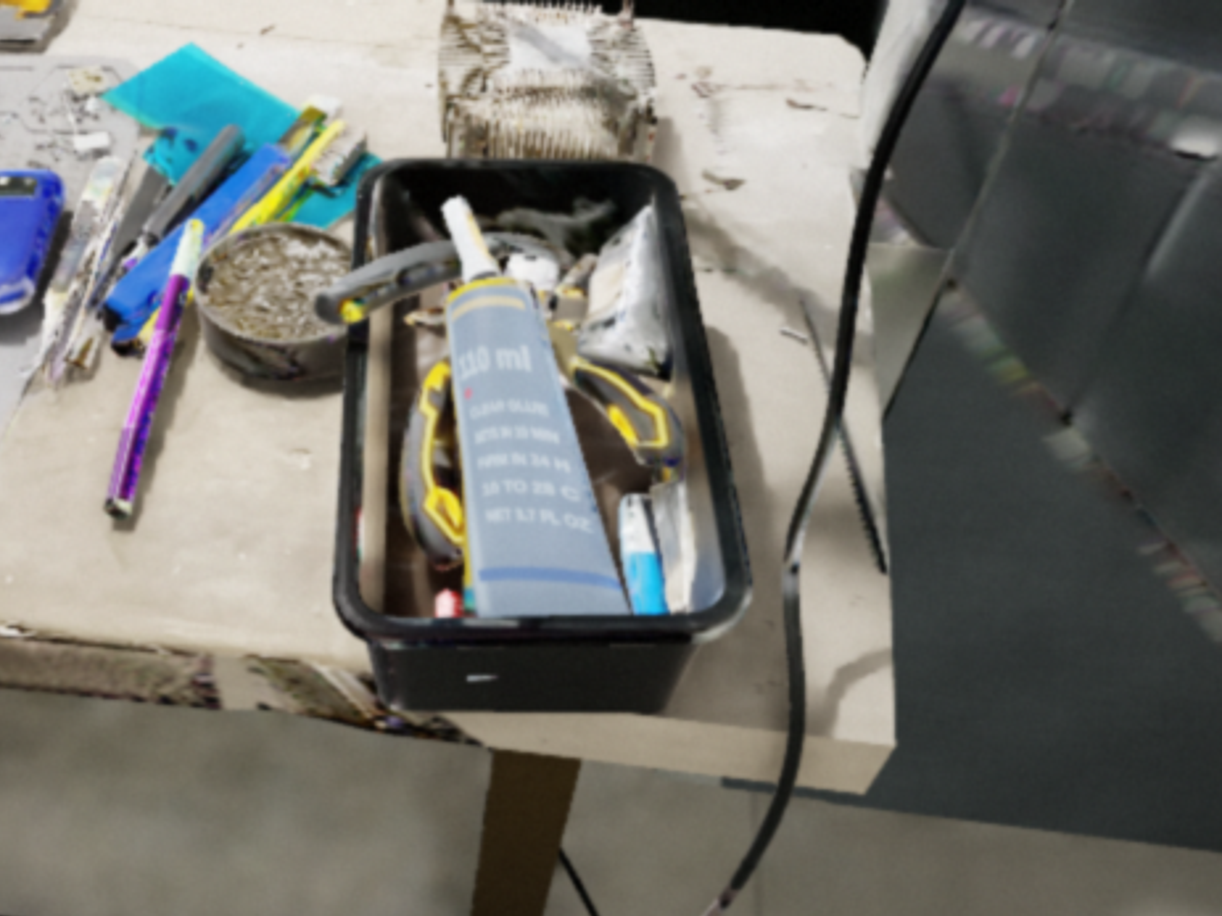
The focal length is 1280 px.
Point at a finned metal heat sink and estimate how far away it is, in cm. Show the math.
Location: (497, 59)
Endpoints: (438, 81), (654, 81)
Size in the image = 654 - 438 = 216 px
Physical size ≈ 8.4 cm
Distance from the camera = focal length × physical size / size in the image = 1280 × 8.4 / 216 = 49.8 cm
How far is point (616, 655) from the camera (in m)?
0.332
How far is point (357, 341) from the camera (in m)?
0.379
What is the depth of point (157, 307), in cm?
45.4
